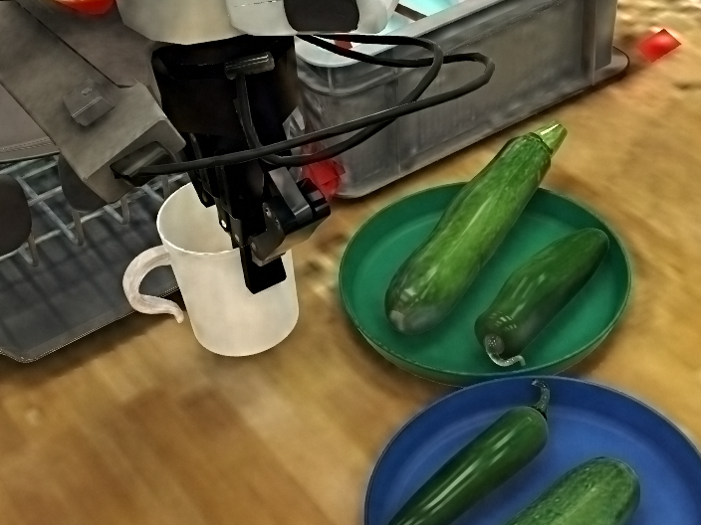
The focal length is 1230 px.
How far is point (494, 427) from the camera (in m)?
0.662
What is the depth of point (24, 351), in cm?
74.1
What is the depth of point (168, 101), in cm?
56.1
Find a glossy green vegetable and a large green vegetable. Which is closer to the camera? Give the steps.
Glossy green vegetable: at (521, 428), depth ~ 65.9 cm
Large green vegetable: at (520, 162), depth ~ 81.3 cm
Compare the depths: 65.9 < 81.3
Answer: glossy green vegetable
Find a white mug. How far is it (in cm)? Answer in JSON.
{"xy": [261, 314], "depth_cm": 69.5}
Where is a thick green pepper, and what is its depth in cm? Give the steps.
Location: (536, 288)
Opposite edges: (514, 270), (563, 308)
Span in the image = sqrt((563 - 514)**2 + (308 - 270)**2) = 62 px
True span ~ 3.8 cm
Distance from the camera = focal length * true span / span in the image = 1230 * 3.8 / 62 = 75.4 cm
